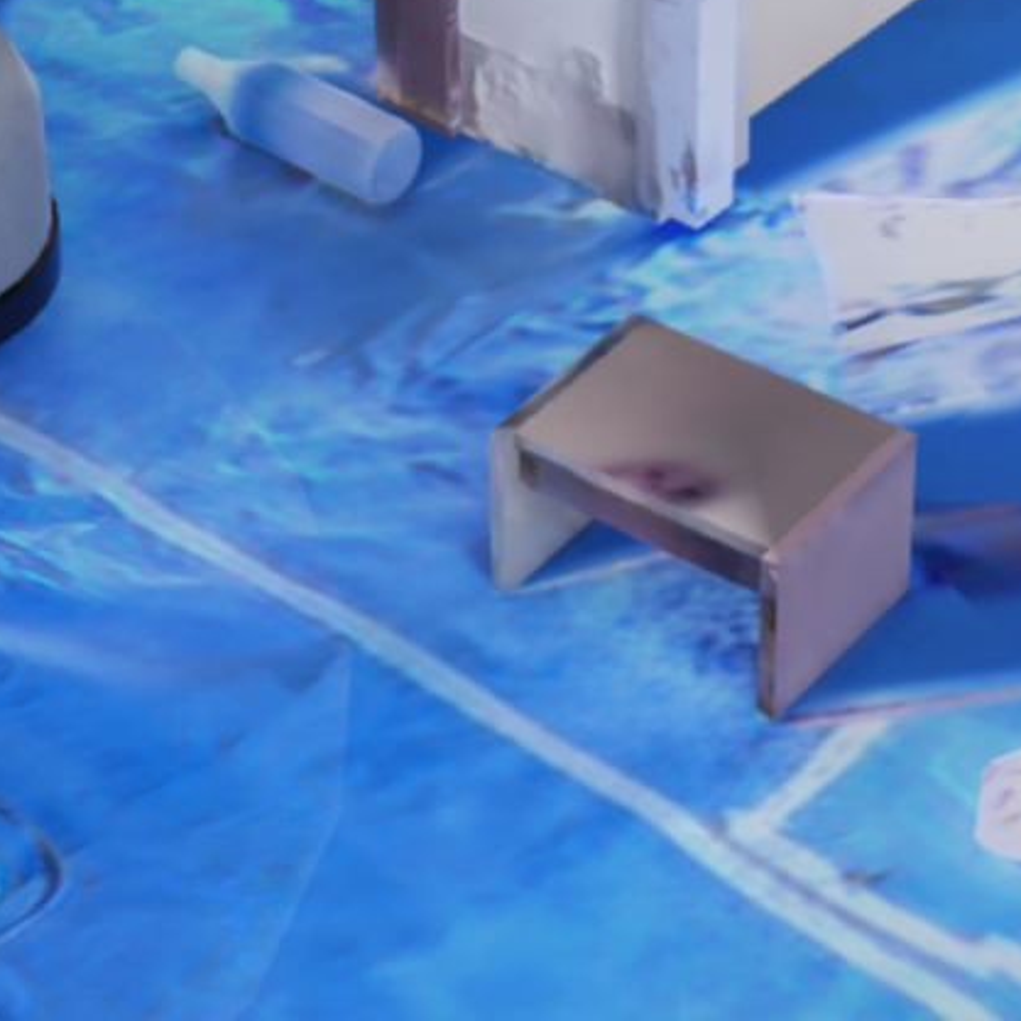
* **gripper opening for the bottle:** 0.07m
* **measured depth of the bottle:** 3.99m
